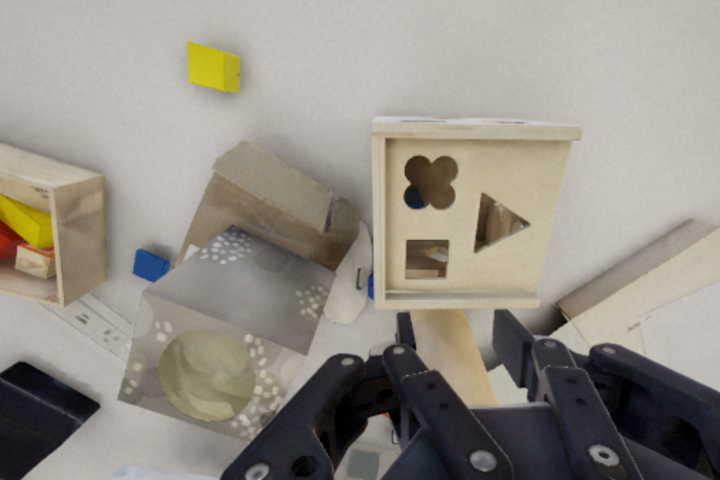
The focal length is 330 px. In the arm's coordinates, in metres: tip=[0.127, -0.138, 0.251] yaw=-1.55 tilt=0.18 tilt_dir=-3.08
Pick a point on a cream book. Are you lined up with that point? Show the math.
Cream book: at (656, 270)
Going straight down, the gripper lands at: (418, 223)
Error right in the picture ~ 0.279 m
Error up in the picture ~ -0.074 m
Picture right, in the arm's axes = (cos(yaw), sin(yaw)) = (cos(-1.55), sin(-1.55)) = (0.021, -1.000)
Picture up, in the arm's axes = (-sin(yaw), cos(yaw)) = (1.000, 0.021)
Move = error right * picture right + error up * picture up = 0.279 * (0.021, -1.000) + (-0.074) * (1.000, 0.021) = (-0.068, -0.281) m
Goal = tip + move = (0.127, -0.138) + (-0.068, -0.281) = (0.059, -0.419) m
Distance to move = sqrt((-0.068)**2 + (-0.281)**2) = 0.289 m
Lined up (within 0.02 m)? 0.289 >= 0.02, so no
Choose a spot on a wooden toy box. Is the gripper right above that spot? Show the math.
Wooden toy box: at (476, 215)
Going straight down, the gripper lands at: (418, 223)
Error right in the picture ~ 0.038 m
Error up in the picture ~ 0.026 m
Picture right, in the arm's axes = (cos(yaw), sin(yaw)) = (cos(-1.55), sin(-1.55)) = (0.021, -1.000)
Picture up, in the arm's axes = (-sin(yaw), cos(yaw)) = (1.000, 0.021)
Move = error right * picture right + error up * picture up = 0.038 * (0.021, -1.000) + 0.026 * (1.000, 0.021) = (0.027, -0.037) m
Goal = tip + move = (0.127, -0.138) + (0.027, -0.037) = (0.154, -0.175) m
Distance to move = sqrt(0.027**2 + (-0.037)**2) = 0.046 m
Lined up (within 0.02 m)? 0.046 >= 0.02, so no
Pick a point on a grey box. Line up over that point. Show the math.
Grey box: at (243, 311)
Going straight down, the gripper lands at: (418, 223)
Error right in the picture ~ -0.136 m
Error up in the picture ~ -0.028 m
Picture right, in the arm's axes = (cos(yaw), sin(yaw)) = (cos(-1.55), sin(-1.55)) = (0.021, -1.000)
Picture up, in the arm's axes = (-sin(yaw), cos(yaw)) = (1.000, 0.021)
Move = error right * picture right + error up * picture up = -0.136 * (0.021, -1.000) + (-0.028) * (1.000, 0.021) = (-0.031, 0.135) m
Goal = tip + move = (0.127, -0.138) + (-0.031, 0.135) = (0.096, -0.003) m
Distance to move = sqrt((-0.031)**2 + 0.135**2) = 0.139 m
Lined up to begin with (within 0.02 m)? 0.139 >= 0.02, so no
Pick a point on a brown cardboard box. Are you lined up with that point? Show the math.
Brown cardboard box: at (293, 209)
Going straight down, the gripper lands at: (418, 223)
Error right in the picture ~ -0.120 m
Error up in the picture ~ 0.014 m
Picture right, in the arm's axes = (cos(yaw), sin(yaw)) = (cos(-1.55), sin(-1.55)) = (0.021, -1.000)
Picture up, in the arm's axes = (-sin(yaw), cos(yaw)) = (1.000, 0.021)
Move = error right * picture right + error up * picture up = -0.120 * (0.021, -1.000) + 0.014 * (1.000, 0.021) = (0.011, 0.120) m
Goal = tip + move = (0.127, -0.138) + (0.011, 0.120) = (0.138, -0.018) m
Distance to move = sqrt(0.011**2 + 0.120**2) = 0.121 m
Lined up (within 0.02 m)? 0.121 >= 0.02, so no
